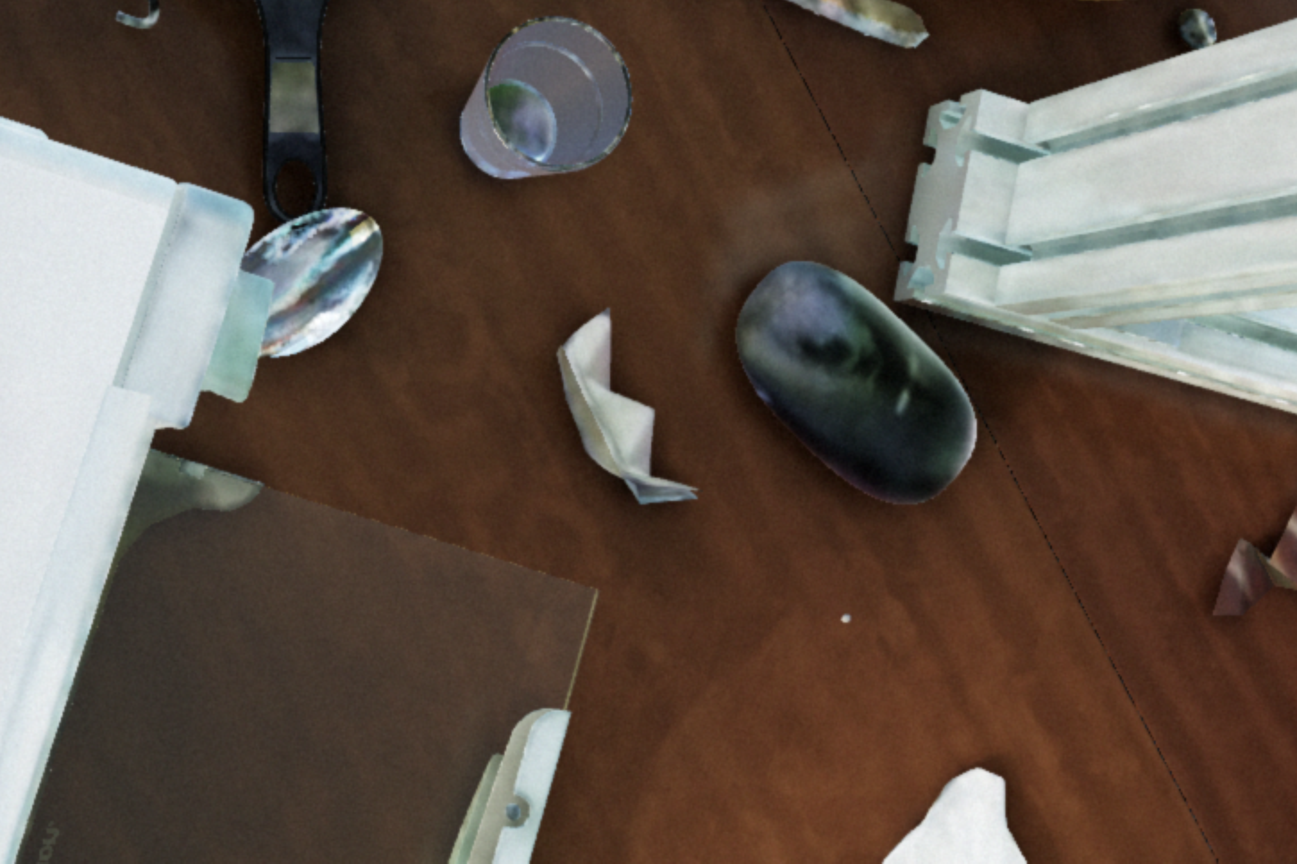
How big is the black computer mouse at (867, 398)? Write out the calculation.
Real size: about 10.1 cm
Opposite edges: (756, 287), (951, 482)
Apparent size = sqrt((951 - 756)^2 + (482 - 287)^2) = 276 px
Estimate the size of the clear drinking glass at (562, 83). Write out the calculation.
Real size: about 6.0 cm
Opposite edges: (515, 178), (591, 27)
Apparent size = sqrt((591 - 515)^2 + (178 - 27)^2) = 169 px
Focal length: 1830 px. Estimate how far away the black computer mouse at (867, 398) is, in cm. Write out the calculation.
Depth = focal length * real size / apparent size = 1830 * 10.1 / 276 = 67.0 cm
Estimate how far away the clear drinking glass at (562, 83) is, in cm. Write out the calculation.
Depth = focal length * real size / apparent size = 1830 * 6.0 / 169 = 65.0 cm
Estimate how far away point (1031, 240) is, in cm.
66.1
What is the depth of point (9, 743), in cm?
41.1
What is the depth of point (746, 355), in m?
0.674
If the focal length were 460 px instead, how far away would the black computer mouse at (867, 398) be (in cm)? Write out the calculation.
Depth = focal length * real size / apparent size = 460 * 10.1 / 276 = 16.8 cm
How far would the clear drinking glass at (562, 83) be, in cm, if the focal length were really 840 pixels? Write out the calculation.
Depth = focal length * real size / apparent size = 840 * 6.0 / 169 = 29.8 cm
